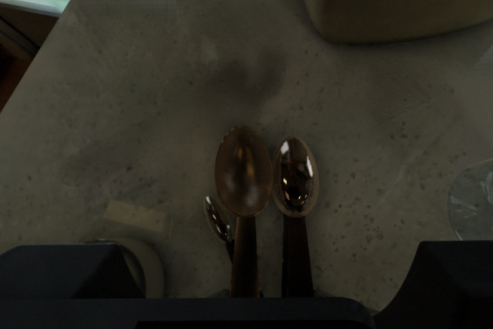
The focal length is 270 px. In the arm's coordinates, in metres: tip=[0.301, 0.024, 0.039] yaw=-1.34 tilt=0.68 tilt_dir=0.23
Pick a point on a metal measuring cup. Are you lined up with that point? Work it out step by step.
Metal measuring cup: pixel (155, 276)
Going straight down, the gripper lands at: (269, 286)
Error right in the image: about -0.064 m
Error up in the image: about 0.008 m
Image right, in the arm's axes = (cos(yaw), sin(yaw)) = (cos(-1.34), sin(-1.34)) = (0.229, -0.973)
Image up, in the arm's axes = (-sin(yaw), cos(yaw)) = (0.973, 0.229)
Move = error right * image right + error up * image up = -0.064 * (0.229, -0.973) + 0.008 * (0.973, 0.229) = (-0.007, 0.064) m
Goal = tip + move = (0.301, 0.024) + (-0.007, 0.064) = (0.294, 0.088) m
Length of the move = sqrt((-0.007)^2 + 0.064^2) = 0.064 m
Lined up (within 0.02 m)? 0.064 >= 0.02, so no
